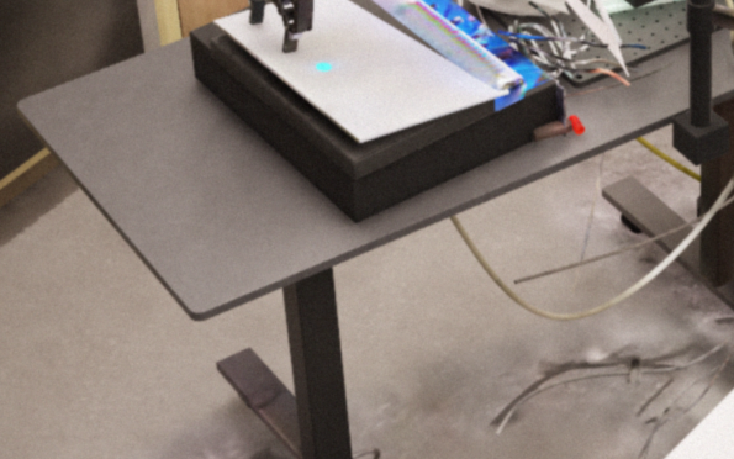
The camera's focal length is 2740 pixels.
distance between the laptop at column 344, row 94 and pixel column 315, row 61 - 0.3 feet
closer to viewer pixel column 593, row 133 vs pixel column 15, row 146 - Pixel column 593, row 133
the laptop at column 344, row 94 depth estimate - 12.7 feet
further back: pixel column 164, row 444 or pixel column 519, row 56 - Pixel column 164, row 444
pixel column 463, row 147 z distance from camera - 12.8 feet
